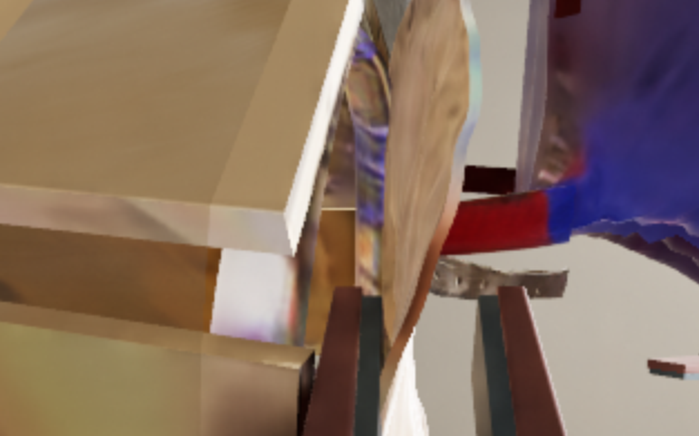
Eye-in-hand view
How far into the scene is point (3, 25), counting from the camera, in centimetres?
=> Roughly 14.3cm.
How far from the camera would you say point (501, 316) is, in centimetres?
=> Approximately 11.1cm.
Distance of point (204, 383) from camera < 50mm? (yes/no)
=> No
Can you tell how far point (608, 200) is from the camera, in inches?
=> Close to 31.9in.
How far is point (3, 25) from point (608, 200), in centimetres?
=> Roughly 75.1cm in a straight line.
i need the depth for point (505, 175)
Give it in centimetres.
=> I'd estimate 134.8cm.
